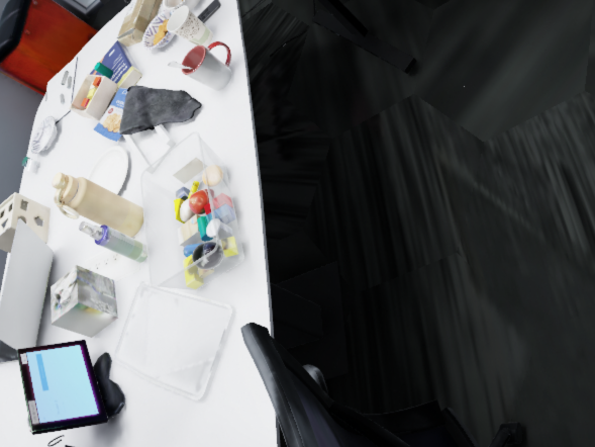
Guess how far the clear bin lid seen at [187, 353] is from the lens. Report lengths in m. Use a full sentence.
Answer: From where the picture was taken, the clear bin lid seen at [187, 353] is about 1.31 m away.
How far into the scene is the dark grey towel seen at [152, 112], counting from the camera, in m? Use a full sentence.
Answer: The dark grey towel seen at [152, 112] lies at roughly 1.69 m from the camera.
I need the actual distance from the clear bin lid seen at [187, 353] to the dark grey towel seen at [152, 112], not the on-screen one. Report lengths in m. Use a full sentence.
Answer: From the clear bin lid seen at [187, 353] to the dark grey towel seen at [152, 112] it is 0.72 m.
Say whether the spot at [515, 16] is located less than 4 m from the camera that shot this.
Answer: yep
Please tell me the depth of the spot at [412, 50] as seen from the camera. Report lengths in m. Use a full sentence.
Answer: From the lens, the spot at [412, 50] is about 2.26 m away.
